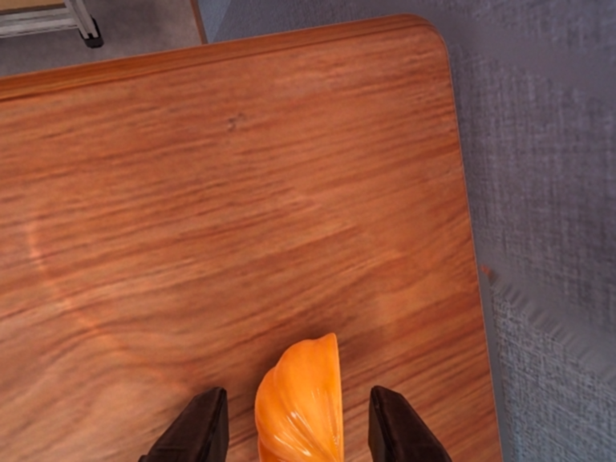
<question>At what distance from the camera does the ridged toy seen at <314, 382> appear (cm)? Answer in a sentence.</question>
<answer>The camera is separated from the ridged toy seen at <314, 382> by 12.1 centimeters.</answer>
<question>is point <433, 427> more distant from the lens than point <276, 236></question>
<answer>Yes</answer>
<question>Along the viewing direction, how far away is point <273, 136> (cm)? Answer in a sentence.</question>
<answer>Judging by eye, point <273, 136> is 14.0 centimeters from the camera.</answer>
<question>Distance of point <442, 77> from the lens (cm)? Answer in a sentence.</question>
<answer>Point <442, 77> is at a depth of 16.3 centimeters.</answer>
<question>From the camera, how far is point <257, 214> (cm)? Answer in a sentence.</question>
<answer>Point <257, 214> appears at a camera distance of 14.2 centimeters.</answer>
